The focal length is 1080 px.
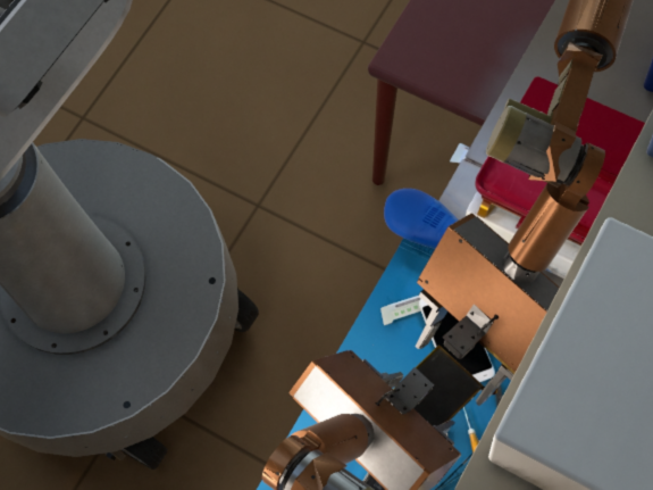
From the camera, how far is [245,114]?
7.662ft

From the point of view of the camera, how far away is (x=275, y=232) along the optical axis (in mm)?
2220

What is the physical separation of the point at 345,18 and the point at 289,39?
136 mm

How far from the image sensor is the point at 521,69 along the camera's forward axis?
1.46 m

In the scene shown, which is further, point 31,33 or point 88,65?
point 88,65

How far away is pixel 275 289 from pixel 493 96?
0.63 meters

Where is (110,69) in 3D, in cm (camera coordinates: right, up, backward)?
(-47.9, 38.8, -240.8)

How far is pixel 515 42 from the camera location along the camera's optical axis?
6.039ft

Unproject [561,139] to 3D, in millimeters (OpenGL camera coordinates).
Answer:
(205, 92, -938)

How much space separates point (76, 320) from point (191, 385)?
0.22m

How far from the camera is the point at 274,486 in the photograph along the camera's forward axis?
2.901 ft

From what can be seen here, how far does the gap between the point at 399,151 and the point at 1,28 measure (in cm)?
155.4

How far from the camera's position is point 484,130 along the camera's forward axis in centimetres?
142.6

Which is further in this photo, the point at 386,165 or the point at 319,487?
the point at 386,165

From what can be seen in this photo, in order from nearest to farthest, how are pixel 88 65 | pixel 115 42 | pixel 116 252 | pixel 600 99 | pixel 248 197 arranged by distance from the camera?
pixel 88 65 → pixel 600 99 → pixel 116 252 → pixel 248 197 → pixel 115 42

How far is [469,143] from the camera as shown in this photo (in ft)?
7.42

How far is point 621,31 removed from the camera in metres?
1.01
